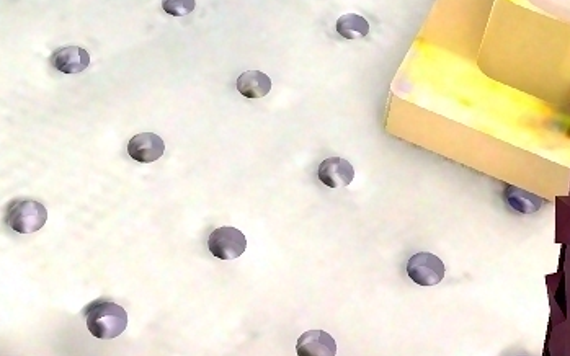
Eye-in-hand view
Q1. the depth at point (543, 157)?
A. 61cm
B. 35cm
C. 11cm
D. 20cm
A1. D.

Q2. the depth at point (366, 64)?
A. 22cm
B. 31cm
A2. A.

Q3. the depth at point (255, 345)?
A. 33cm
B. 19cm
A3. B.

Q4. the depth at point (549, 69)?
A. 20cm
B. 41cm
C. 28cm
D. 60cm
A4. A.

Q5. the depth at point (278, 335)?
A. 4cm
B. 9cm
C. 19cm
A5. C.

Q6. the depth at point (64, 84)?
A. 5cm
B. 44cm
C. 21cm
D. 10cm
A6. C.

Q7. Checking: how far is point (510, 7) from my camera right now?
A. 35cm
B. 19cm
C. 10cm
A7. B.

